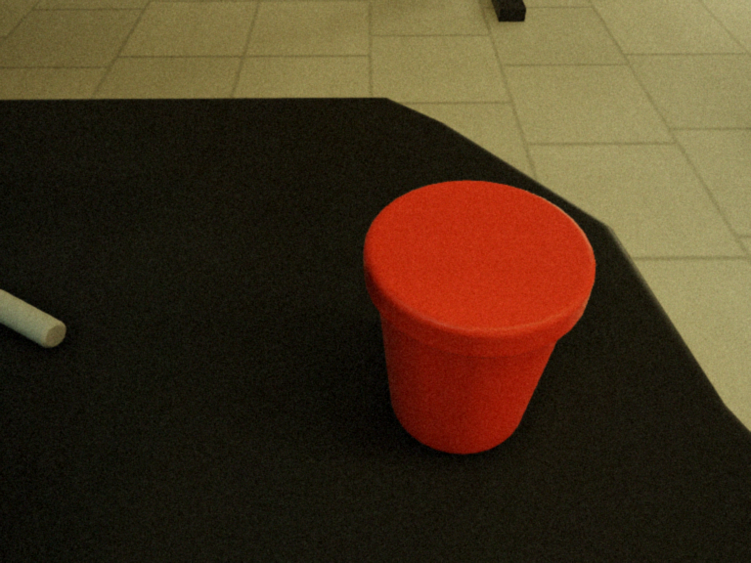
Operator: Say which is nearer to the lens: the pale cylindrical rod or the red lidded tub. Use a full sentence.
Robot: Comparing how far the pale cylindrical rod and the red lidded tub are from the camera, the nearer is the red lidded tub.
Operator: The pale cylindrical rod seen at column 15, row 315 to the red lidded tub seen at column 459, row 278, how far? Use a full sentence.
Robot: The distance from the pale cylindrical rod seen at column 15, row 315 to the red lidded tub seen at column 459, row 278 is 16 centimeters.
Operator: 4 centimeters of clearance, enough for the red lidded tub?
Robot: no
